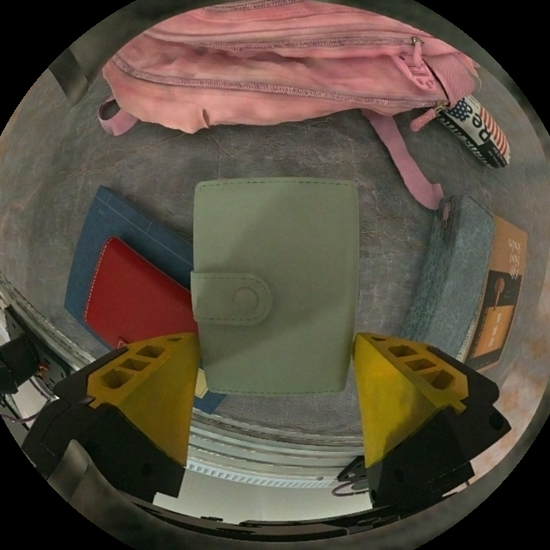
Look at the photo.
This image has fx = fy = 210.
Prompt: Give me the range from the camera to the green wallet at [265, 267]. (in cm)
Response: 8.7 cm

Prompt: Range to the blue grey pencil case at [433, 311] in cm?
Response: 13.3 cm

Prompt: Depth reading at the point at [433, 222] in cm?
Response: 15.0 cm

